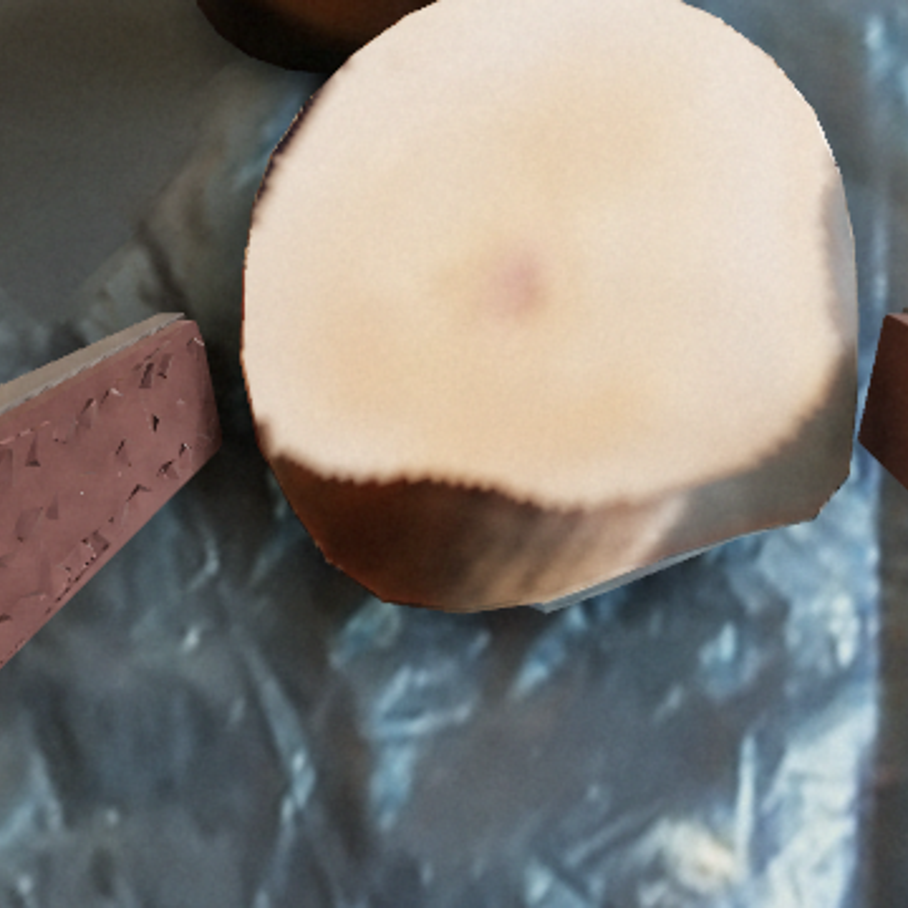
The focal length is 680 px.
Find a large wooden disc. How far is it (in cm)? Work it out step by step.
Position in the image: (498, 245)
Endpoints: (242, 306), (856, 306)
Apparent size = 856 − 242 = 614 px
Physical size ≈ 8.3 cm
Depth = focal length × physical size / apparent size = 680 × 8.3 / 614 = 9.2 cm
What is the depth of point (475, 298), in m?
0.092
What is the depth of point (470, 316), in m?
0.091
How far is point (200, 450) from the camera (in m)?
0.096
